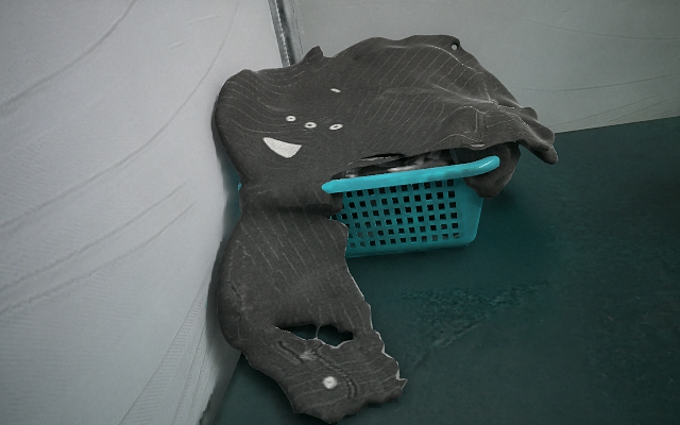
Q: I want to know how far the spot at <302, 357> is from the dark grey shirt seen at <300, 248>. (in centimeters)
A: 11.2
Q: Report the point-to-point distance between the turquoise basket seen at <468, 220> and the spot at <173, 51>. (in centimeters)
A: 31.1
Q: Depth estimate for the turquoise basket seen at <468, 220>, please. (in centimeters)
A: 52.4
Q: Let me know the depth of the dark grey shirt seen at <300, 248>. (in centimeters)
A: 51.0
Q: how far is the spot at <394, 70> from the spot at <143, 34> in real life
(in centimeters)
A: 30.8
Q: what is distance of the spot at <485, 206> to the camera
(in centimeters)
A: 62.1
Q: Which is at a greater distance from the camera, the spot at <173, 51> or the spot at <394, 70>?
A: spot at <394, 70>
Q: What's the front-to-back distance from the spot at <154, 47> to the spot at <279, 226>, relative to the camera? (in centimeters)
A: 7.3
